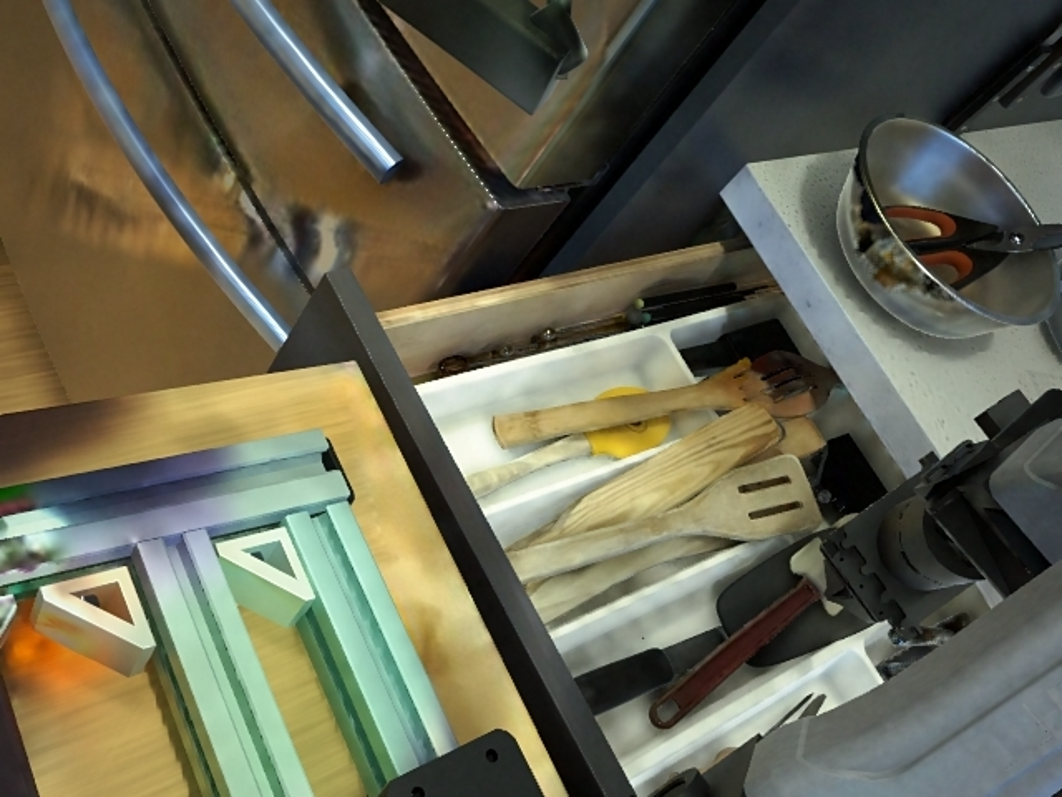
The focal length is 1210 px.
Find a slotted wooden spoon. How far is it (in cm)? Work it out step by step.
Pixel: (798, 402)
Edge pixels: (753, 362), (822, 406)
Size in pixels = √((822 - 753)² + (406 - 362)²) = 82 px
Physical size ≈ 6.5 cm
Depth = focal length × physical size / size in pixels = 1210 × 6.5 / 82 = 95.9 cm
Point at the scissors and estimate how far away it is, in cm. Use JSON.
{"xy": [943, 249], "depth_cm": 93.6}
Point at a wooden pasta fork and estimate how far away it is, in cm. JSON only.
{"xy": [701, 397], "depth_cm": 93.8}
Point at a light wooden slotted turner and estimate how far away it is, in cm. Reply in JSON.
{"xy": [732, 520], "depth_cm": 87.4}
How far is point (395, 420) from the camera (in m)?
0.72
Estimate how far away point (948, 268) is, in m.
0.99
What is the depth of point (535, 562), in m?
0.80
